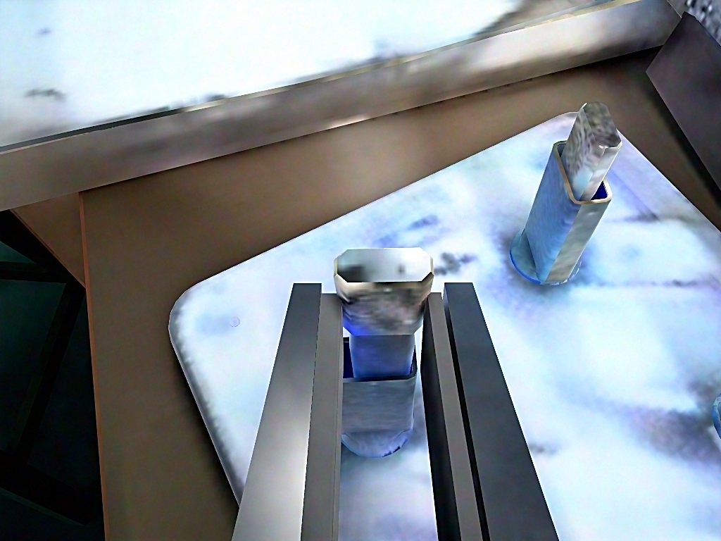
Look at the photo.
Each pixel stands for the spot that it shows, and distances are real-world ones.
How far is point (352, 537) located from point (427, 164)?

Approximately 12.1 cm.

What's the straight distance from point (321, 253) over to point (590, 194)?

Approximately 7.3 cm.

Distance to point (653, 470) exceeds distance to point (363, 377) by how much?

Approximately 2.6 cm.

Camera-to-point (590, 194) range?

Approximately 13.2 cm.

